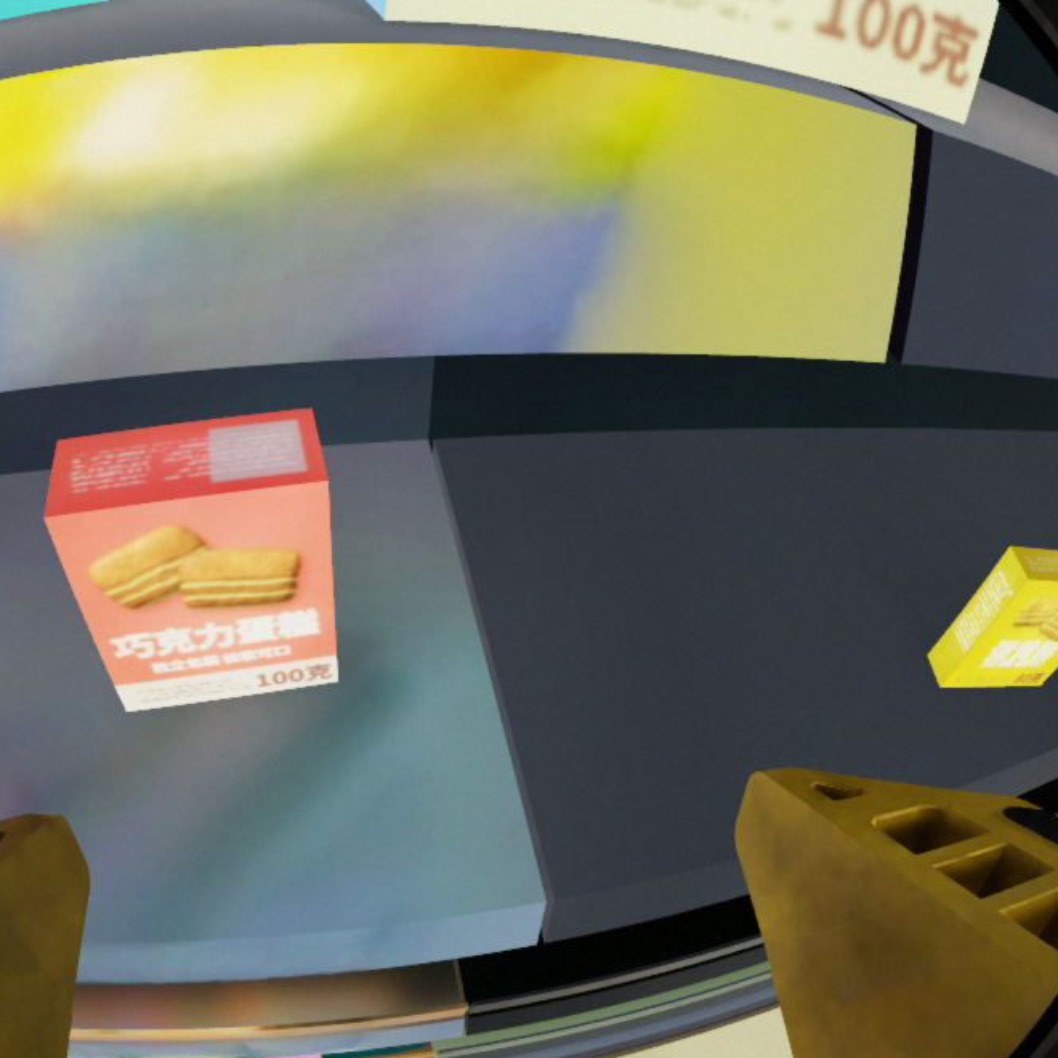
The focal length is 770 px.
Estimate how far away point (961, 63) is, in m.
0.073
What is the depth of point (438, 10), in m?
0.068
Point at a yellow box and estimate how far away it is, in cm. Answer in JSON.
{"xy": [1053, 593], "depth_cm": 26.3}
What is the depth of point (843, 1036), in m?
0.066
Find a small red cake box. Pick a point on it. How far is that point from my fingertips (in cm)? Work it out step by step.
Where the fingertips would meet: pixel (408, 840), depth ≈ 9.6 cm
Small red cake box: pixel (223, 510), depth ≈ 22.7 cm
Ahead = object depth - fingertip depth = 22.7 - 9.6 = 13.1 cm
Right of the fingertips ≈ -5.8 cm
Down from the fingertips ≈ -5.1 cm
Total distance = √(ahead² + right² + down²) = √(13.1² + (-5.8)² + (-5.1)²) = 15.2 cm
